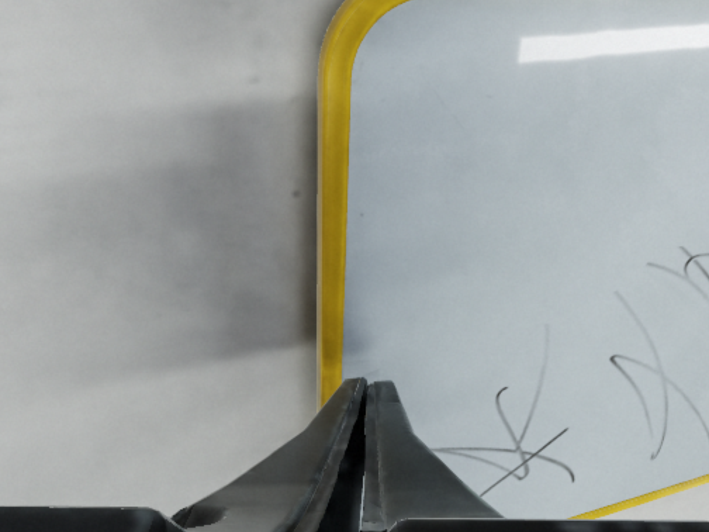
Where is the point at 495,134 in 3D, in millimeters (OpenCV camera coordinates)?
(32, -30, 140)

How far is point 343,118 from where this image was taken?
12.6 centimetres

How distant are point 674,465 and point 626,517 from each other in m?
0.042

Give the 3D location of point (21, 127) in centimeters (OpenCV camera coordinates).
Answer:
(-6.0, -2.5, 11.6)

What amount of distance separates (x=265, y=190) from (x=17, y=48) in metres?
0.051

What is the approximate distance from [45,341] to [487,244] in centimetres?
10.5

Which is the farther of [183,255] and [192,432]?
[192,432]

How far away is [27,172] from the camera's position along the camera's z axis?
0.120 metres

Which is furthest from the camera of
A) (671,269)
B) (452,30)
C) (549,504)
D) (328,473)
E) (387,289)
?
(549,504)

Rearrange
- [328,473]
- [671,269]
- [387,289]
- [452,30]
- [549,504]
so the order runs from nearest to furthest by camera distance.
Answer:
[328,473] < [452,30] < [387,289] < [671,269] < [549,504]

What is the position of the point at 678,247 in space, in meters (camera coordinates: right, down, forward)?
(0.097, -0.006, 0.181)

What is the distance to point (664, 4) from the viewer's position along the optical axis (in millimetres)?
135

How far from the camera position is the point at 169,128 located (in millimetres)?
123

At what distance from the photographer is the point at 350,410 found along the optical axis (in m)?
0.123

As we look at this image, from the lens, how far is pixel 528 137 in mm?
143

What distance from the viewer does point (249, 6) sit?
0.379 feet

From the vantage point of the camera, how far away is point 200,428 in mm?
169

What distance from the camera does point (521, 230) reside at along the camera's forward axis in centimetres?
15.8

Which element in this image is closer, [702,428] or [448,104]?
[448,104]

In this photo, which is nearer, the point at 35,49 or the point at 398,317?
the point at 35,49

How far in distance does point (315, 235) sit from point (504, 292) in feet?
0.185

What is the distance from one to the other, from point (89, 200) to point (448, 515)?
0.094 metres

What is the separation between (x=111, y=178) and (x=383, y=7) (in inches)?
2.44
